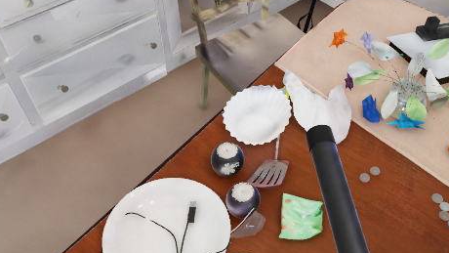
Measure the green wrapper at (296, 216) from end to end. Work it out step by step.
Physical size: about 7.7 cm
Edge pixels: (281, 215), (321, 218)
Size in pixels = sqrt((321 - 281)^2 + (218 - 215)^2) = 40 px
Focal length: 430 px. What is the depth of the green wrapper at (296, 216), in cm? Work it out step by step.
Distance from the camera = focal length * physical size / size in pixels = 430 * 7.7 / 40 = 82.8 cm
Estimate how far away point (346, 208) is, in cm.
36.4
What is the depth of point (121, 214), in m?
0.776
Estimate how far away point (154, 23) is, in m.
1.925
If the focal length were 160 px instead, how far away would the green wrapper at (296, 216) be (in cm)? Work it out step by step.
Distance from the camera = focal length * physical size / size in pixels = 160 * 7.7 / 40 = 30.8 cm
